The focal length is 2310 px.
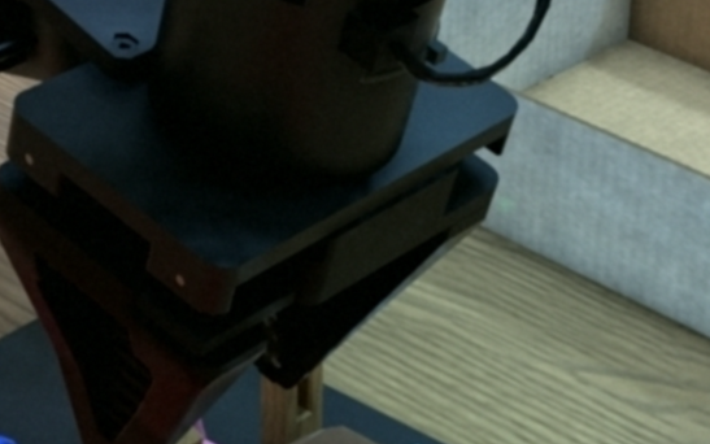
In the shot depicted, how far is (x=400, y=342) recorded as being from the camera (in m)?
0.764

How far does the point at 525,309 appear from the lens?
2.571ft

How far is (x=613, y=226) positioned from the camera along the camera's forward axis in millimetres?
781

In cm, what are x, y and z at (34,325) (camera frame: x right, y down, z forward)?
(-10.5, 3.4, 75.9)

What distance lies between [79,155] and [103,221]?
2.2 centimetres

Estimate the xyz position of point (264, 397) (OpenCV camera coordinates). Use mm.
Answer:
(-26, 50, 663)

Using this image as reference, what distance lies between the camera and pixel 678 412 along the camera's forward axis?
0.732m

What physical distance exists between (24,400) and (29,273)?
220mm

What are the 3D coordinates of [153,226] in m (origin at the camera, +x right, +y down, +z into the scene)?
(-0.040, 0.001, 0.466)

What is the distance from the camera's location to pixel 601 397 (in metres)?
0.739

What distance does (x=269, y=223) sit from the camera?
1.551 ft

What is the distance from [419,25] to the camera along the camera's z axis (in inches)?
18.48

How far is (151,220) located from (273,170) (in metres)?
0.030

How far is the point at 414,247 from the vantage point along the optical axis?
0.519m

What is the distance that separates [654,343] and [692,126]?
6.04 inches

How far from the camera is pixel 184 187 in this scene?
1.560 feet
